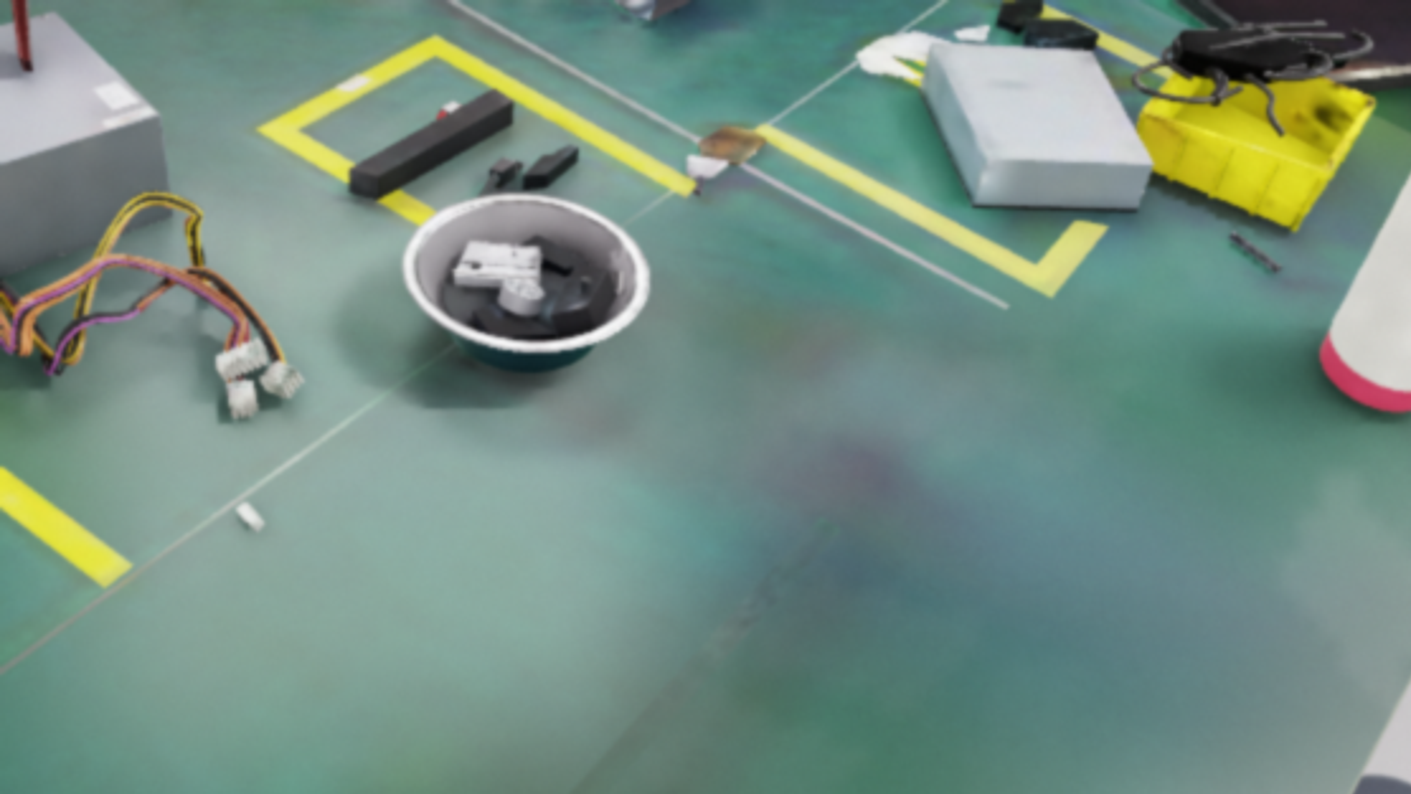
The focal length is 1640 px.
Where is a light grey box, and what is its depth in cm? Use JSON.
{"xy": [1069, 133], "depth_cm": 133.1}
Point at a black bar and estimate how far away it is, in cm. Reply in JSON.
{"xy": [450, 133], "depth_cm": 122.8}
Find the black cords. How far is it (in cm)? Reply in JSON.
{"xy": [1232, 52], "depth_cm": 141.2}
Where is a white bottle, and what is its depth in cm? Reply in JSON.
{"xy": [1409, 275], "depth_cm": 115.2}
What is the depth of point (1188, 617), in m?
1.048
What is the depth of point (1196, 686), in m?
1.010
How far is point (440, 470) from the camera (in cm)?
102.4
